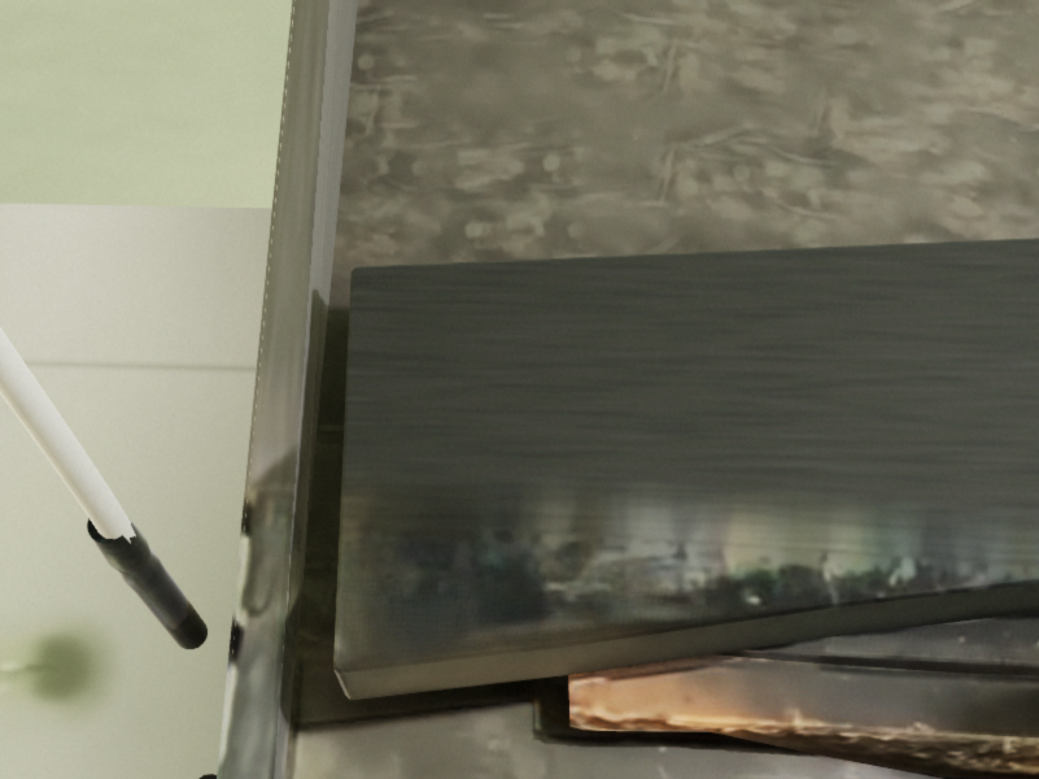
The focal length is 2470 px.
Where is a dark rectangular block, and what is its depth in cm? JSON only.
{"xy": [497, 439], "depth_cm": 64.2}
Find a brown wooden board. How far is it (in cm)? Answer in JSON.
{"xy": [720, 697], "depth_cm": 64.1}
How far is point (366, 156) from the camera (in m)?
0.73
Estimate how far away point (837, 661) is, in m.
0.65
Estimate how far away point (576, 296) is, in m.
0.65
